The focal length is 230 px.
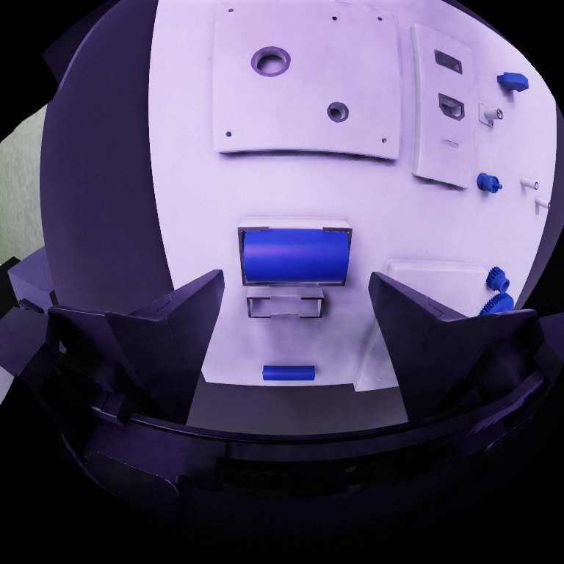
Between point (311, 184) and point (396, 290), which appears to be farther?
point (311, 184)

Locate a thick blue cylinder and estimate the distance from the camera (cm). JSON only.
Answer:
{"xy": [327, 255], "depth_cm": 12.1}

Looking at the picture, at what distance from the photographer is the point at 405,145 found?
114mm

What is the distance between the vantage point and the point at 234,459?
0.028 metres

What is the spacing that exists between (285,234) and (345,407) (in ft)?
0.866

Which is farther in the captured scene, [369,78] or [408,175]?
[408,175]

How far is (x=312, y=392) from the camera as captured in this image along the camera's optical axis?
9.90 inches

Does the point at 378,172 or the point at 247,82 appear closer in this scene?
the point at 247,82

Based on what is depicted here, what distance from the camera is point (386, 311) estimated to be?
0.304 feet

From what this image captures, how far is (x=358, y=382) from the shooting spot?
0.693ft

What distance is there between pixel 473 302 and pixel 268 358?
0.671ft

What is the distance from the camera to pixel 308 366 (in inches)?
8.16

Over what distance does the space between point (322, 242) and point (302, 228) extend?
0.015 meters

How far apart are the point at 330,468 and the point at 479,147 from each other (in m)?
0.209

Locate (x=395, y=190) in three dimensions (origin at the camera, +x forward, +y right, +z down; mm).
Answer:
(130, 75, -60)

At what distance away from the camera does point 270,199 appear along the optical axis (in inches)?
5.35

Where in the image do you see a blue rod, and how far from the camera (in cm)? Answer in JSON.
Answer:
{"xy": [277, 371], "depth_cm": 20.3}

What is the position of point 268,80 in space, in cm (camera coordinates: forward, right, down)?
(9.1, -0.7, -11.1)

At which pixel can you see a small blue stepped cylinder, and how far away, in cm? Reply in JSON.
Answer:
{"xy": [483, 178], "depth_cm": 11.2}

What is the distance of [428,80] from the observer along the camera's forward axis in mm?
81
